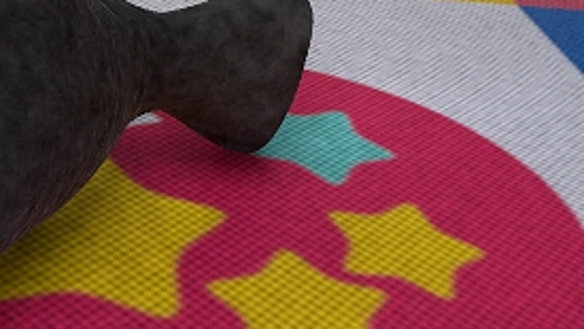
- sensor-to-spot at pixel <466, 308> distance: 150 millimetres.
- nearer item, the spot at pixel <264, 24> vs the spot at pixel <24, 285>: The spot at pixel <24, 285>.
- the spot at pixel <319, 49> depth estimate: 227 millimetres.
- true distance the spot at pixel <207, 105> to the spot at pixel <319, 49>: 67 millimetres.
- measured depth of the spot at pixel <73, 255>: 142 millimetres.
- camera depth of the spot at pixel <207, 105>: 165 millimetres.
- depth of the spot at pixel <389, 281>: 152 millimetres.
